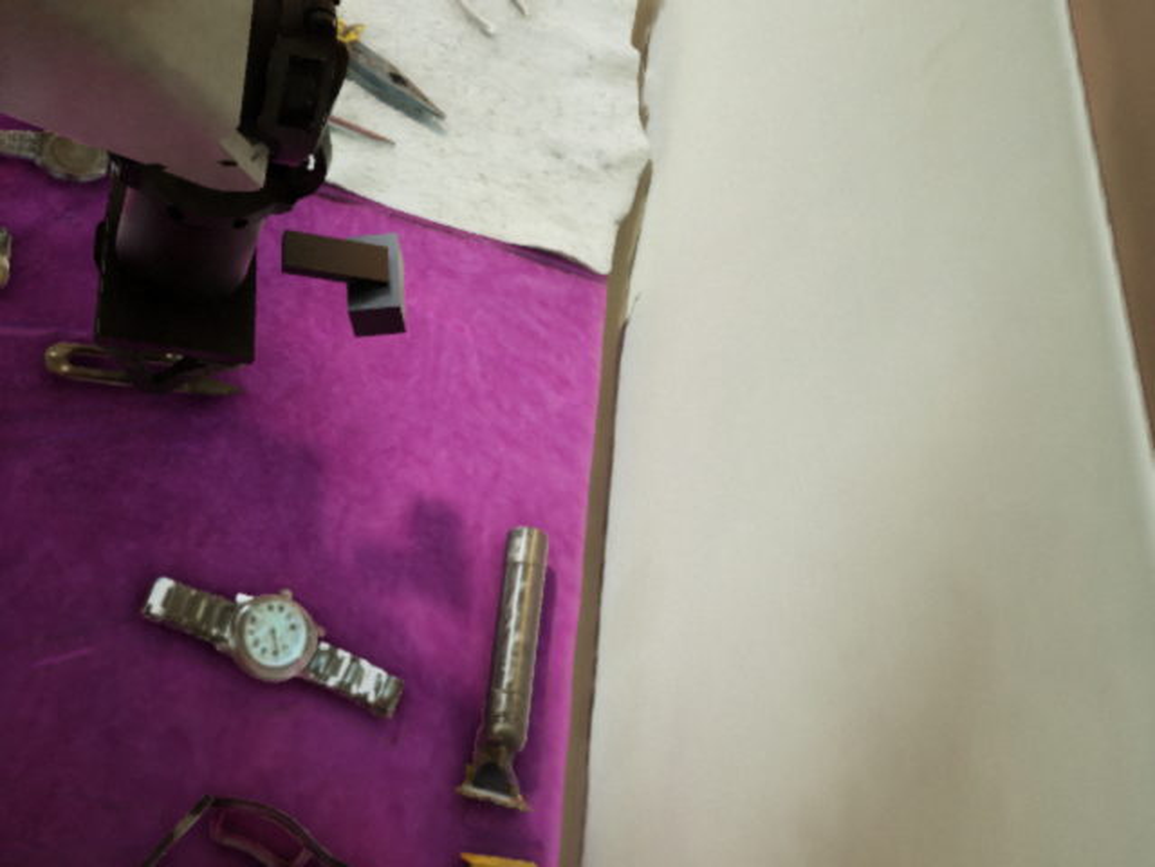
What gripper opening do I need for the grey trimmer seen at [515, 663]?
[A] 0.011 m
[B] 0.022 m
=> [B]
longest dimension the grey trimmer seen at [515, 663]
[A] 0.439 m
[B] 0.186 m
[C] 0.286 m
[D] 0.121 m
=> [D]
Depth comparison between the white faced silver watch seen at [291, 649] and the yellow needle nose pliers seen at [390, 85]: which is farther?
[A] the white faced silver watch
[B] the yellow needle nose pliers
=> [B]
